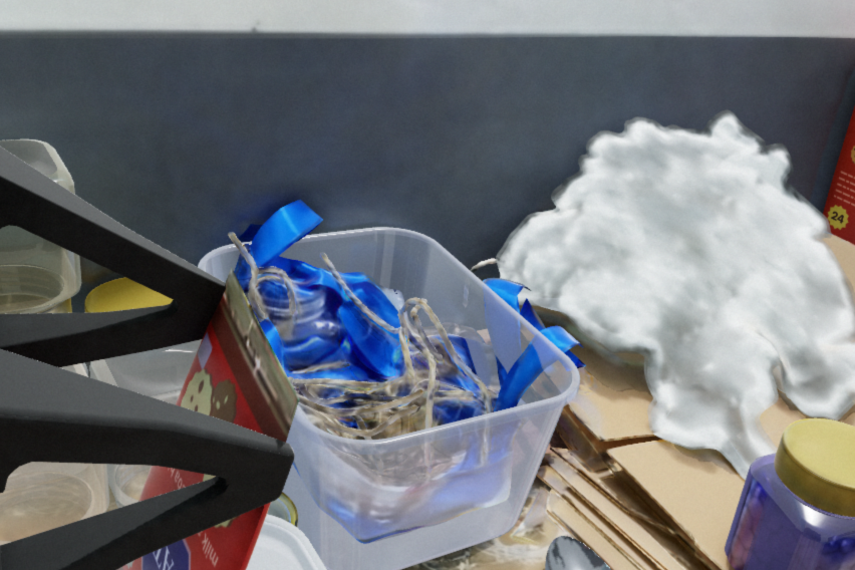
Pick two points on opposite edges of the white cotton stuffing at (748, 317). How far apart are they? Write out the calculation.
Actual size ≈ 25.1 cm
Endpoints: (579, 156), (846, 411)
Apparent size = √((846 - 579)² + (411 - 156)²) = 369 px
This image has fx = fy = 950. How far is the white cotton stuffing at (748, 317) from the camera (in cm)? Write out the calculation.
Depth = focal length × actual size / apparent size = 950 × 25.1 / 369 = 64.6 cm
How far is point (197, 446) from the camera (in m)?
0.194
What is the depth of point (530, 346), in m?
0.525
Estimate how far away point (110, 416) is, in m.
0.176
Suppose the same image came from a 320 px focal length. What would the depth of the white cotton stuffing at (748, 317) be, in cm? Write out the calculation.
Depth = focal length × actual size / apparent size = 320 × 25.1 / 369 = 21.8 cm
